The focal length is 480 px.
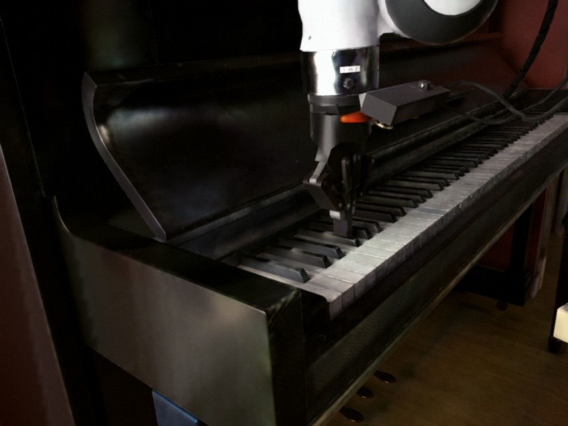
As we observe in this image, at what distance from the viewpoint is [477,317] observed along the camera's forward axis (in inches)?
68.96

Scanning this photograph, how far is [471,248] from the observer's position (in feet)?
2.373

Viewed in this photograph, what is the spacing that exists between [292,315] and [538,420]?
1.226 metres

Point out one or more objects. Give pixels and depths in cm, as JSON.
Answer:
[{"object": "piano keyboard lid", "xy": [166, 122], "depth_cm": 57.8}]

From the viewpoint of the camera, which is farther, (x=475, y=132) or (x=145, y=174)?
(x=475, y=132)

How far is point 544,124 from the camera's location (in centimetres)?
125.4

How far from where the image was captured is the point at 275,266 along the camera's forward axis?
21.38 inches

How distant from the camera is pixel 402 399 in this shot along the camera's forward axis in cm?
138.3

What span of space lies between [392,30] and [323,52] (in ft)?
0.266

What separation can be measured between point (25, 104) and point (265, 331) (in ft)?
1.153

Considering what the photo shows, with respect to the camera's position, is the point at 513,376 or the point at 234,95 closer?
the point at 234,95

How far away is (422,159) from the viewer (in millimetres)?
940

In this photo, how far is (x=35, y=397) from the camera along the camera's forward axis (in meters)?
0.696

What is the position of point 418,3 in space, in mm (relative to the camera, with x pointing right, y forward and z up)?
(116, 409, 180)

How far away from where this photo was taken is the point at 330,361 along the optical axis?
444mm

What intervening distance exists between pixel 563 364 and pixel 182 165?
4.786 ft

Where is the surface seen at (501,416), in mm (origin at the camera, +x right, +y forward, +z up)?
(595, 1302, -557)

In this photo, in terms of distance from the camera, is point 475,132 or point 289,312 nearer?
point 289,312
